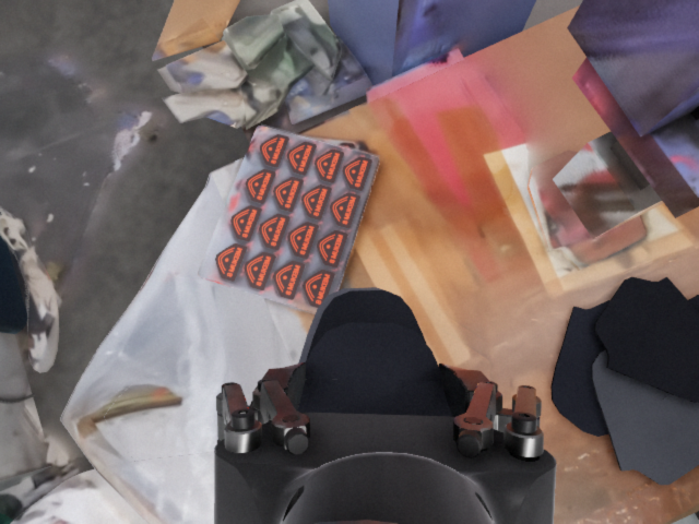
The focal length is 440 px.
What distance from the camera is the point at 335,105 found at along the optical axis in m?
0.607

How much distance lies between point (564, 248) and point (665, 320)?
0.111 metres

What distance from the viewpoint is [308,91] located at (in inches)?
24.19

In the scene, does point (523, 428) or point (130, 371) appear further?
point (130, 371)

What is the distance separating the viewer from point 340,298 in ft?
1.036

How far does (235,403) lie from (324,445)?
0.033 m

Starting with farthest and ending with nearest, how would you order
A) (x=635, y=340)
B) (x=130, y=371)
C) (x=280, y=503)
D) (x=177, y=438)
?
(x=177, y=438) → (x=130, y=371) → (x=635, y=340) → (x=280, y=503)

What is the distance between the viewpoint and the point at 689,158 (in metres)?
0.270

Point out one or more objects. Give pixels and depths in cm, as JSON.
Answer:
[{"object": "orange logo sheet", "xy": [270, 226], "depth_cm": 44.5}, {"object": "crumpled scrap", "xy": [245, 42], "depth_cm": 55.1}]

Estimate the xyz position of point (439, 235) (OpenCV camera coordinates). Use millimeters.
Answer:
(93, -27, 449)

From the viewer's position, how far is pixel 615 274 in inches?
17.05

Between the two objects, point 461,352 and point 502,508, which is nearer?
point 502,508

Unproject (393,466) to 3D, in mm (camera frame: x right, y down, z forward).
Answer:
(9, 41, 88)

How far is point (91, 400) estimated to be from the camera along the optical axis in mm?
768

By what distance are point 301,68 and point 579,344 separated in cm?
47.5

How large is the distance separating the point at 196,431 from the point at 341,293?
0.592 metres

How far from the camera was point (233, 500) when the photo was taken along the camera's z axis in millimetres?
112

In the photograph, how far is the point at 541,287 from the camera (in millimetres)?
432
